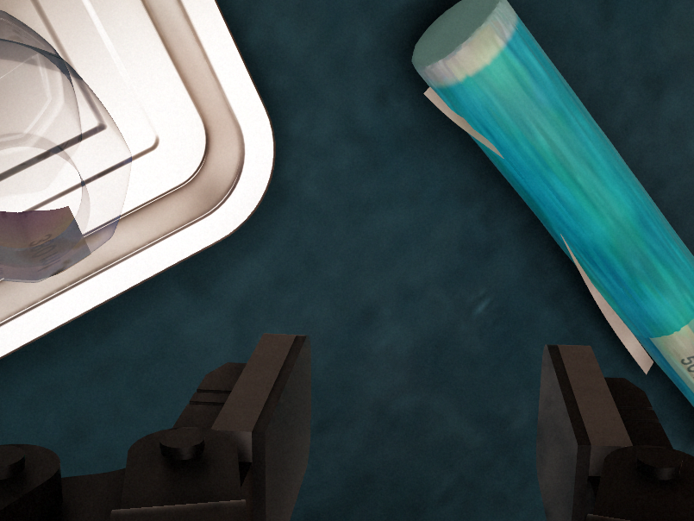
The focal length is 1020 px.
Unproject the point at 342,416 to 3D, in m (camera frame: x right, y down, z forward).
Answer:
(-0.002, 0.074, 0.485)

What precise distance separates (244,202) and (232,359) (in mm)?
79

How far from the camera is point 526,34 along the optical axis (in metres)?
0.413

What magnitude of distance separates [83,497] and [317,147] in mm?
332

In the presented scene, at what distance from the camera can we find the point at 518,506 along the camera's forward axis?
0.541 metres

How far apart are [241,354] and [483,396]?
0.424ft

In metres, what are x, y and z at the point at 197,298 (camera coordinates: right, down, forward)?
(-0.063, 0.016, 0.442)

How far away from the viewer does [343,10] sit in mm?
425

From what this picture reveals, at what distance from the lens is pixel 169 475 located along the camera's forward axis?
0.111 meters

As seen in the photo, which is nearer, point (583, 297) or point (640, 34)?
point (640, 34)

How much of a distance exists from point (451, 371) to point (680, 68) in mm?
186

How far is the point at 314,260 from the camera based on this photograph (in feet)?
1.493

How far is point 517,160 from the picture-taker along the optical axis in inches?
16.97

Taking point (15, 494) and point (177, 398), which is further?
point (177, 398)

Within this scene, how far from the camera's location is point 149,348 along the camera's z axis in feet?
1.448

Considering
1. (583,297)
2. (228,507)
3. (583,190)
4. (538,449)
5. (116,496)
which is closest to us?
(228,507)

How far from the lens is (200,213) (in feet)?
1.349

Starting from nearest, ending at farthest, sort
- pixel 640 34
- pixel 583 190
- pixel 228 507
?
pixel 228 507 < pixel 583 190 < pixel 640 34

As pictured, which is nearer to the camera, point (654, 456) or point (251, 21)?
point (654, 456)

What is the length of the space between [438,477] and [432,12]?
23.0cm

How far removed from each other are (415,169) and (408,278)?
0.169 ft

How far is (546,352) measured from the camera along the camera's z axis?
0.152 metres

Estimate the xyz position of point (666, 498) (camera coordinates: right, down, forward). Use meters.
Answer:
(0.034, 0.025, 0.106)
